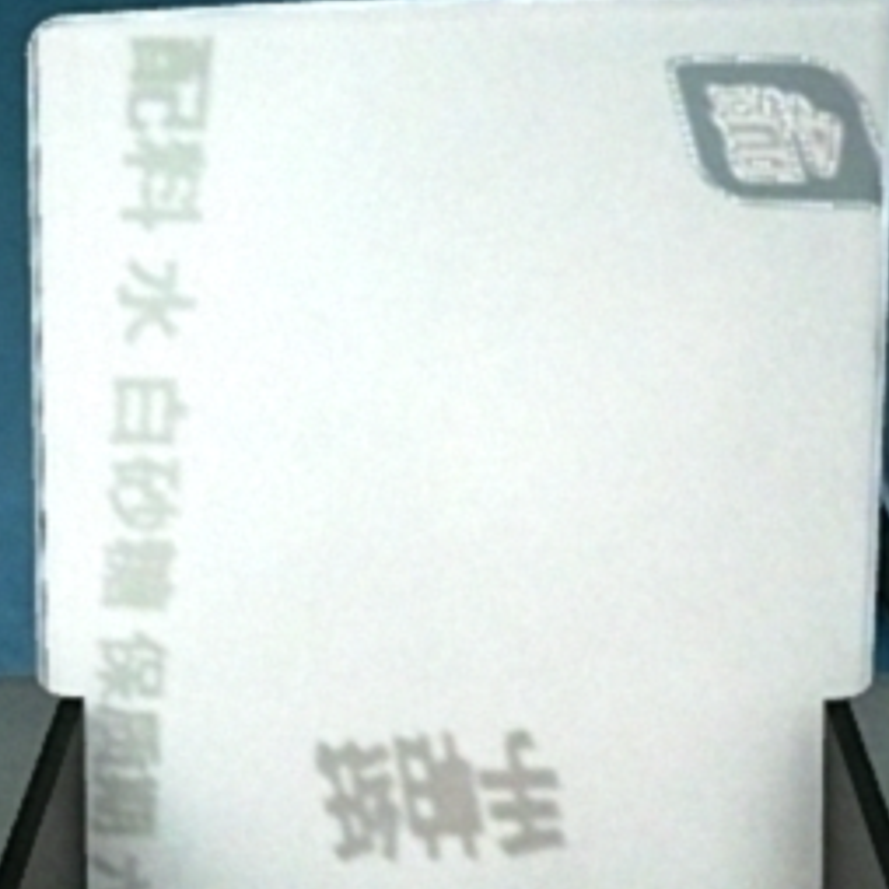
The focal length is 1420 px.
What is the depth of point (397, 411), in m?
0.089
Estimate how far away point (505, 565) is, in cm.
9.0
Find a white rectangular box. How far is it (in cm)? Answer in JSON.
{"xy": [313, 509], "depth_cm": 9.0}
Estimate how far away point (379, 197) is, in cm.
8.8
